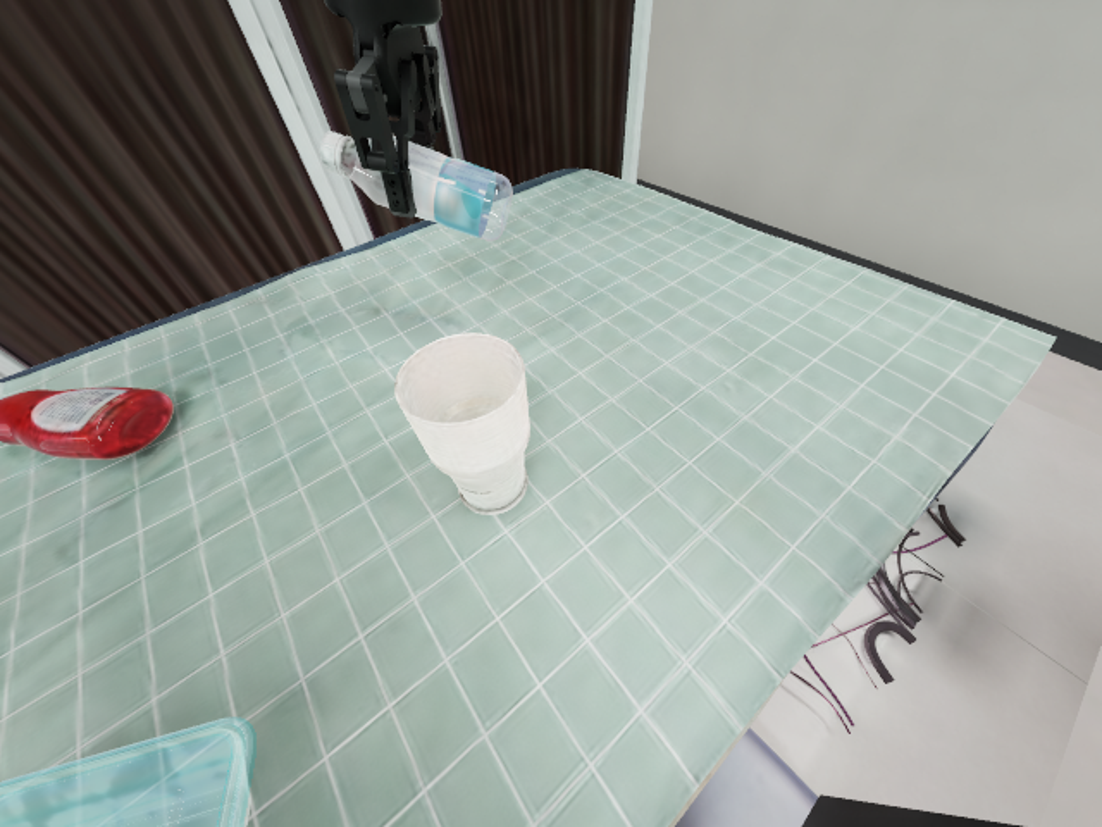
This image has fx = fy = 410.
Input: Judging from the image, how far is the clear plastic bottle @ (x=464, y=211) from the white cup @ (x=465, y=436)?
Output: ~218 mm
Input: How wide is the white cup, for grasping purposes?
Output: ~72 mm
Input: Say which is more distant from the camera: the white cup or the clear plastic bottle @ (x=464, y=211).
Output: the clear plastic bottle
